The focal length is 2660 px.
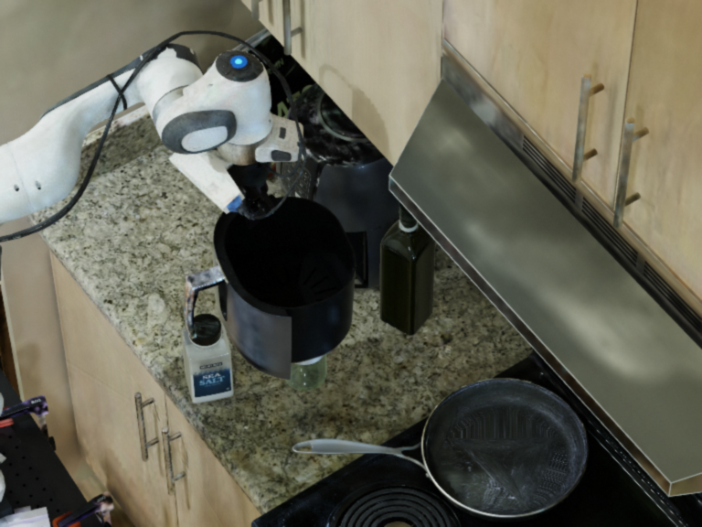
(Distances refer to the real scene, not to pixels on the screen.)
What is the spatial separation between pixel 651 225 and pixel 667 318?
141mm

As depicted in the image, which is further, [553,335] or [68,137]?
[68,137]

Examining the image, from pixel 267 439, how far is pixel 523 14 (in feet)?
4.06

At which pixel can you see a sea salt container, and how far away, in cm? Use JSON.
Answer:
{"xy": [211, 380], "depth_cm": 447.2}

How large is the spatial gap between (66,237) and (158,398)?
331 mm

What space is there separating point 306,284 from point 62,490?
0.65 m

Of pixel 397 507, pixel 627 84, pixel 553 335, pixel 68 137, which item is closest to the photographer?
pixel 627 84

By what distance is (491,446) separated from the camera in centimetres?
438.6

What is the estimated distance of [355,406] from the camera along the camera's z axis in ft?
14.81

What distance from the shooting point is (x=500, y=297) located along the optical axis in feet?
11.80

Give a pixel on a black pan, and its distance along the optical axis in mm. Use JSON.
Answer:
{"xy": [521, 455], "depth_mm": 4375}

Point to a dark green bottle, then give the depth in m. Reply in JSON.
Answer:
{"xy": [406, 274], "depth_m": 4.474}

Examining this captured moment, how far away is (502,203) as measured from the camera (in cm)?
365.3

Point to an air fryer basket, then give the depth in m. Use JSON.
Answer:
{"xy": [252, 323], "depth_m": 4.039}

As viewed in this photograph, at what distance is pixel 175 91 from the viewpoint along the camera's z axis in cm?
390.2

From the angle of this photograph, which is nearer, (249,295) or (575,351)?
(575,351)

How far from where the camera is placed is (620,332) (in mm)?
3518

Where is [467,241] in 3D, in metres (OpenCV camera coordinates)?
(0.160, -0.031, 3.647)

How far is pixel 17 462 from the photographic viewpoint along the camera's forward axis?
456.9cm

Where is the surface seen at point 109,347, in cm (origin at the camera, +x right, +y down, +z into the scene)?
(-44.3, 15.3, 487.1)

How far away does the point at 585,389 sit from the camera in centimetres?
350.0
